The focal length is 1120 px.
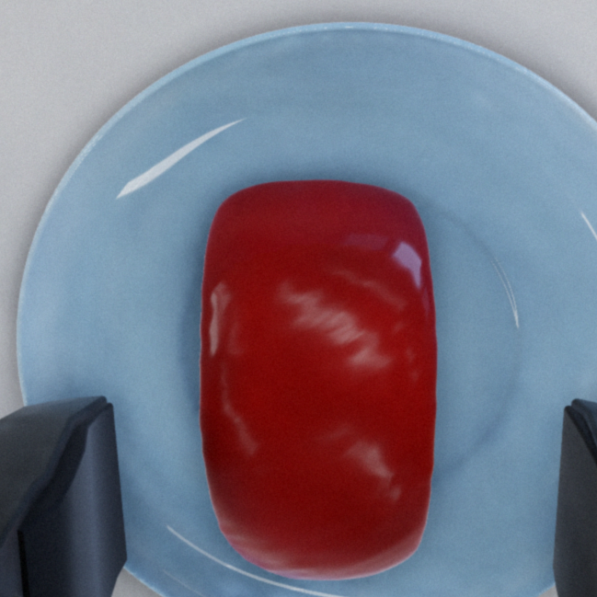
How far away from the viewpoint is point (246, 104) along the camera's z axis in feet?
0.500

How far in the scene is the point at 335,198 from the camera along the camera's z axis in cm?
14.4

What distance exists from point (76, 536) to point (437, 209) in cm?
6.9

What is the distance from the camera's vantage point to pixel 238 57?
146 mm

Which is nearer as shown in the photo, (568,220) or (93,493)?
(93,493)

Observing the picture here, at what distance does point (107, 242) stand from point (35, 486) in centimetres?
5.4

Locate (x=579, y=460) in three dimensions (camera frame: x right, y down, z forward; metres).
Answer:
(0.032, 0.019, 0.128)

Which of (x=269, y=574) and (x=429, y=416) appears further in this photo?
(x=269, y=574)

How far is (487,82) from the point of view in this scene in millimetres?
148

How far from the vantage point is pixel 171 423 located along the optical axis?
0.169 metres

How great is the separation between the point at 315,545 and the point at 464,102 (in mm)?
62

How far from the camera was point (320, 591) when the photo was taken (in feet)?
0.572

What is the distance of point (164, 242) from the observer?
0.160 m

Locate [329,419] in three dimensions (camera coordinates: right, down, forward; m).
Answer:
(0.004, 0.015, 0.138)

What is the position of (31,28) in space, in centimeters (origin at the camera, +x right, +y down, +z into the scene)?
(-3.6, -3.7, 15.5)

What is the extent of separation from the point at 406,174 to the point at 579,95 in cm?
2.6

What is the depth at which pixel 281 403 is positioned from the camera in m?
0.137

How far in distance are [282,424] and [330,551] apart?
2.2 centimetres

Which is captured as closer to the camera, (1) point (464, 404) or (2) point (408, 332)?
(2) point (408, 332)

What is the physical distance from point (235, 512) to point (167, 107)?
5.4 cm

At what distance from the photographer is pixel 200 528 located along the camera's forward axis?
0.567 feet
